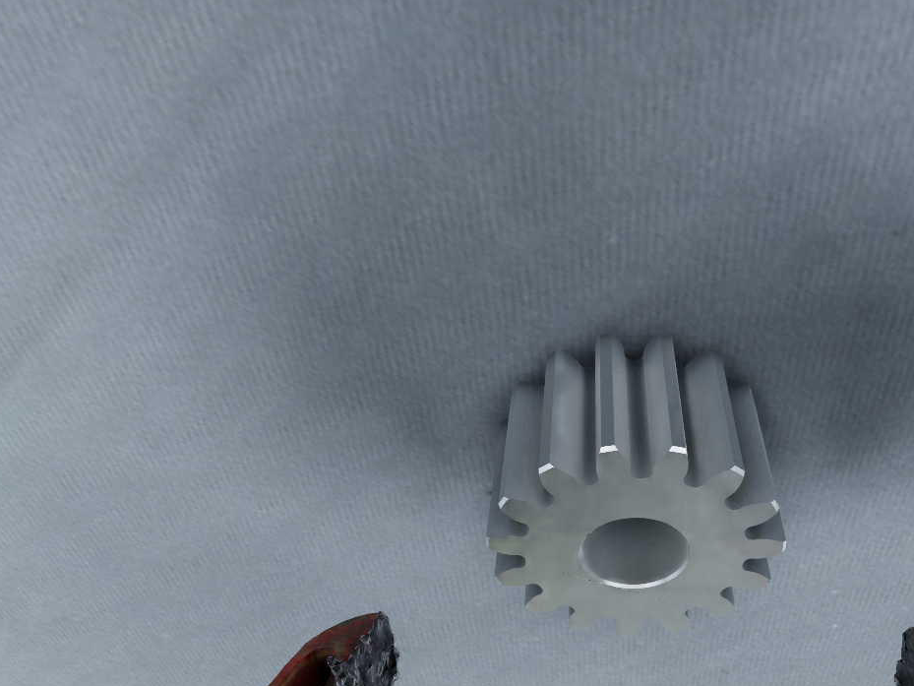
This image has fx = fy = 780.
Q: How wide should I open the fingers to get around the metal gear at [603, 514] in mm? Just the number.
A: 40
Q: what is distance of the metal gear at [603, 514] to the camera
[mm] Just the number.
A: 105
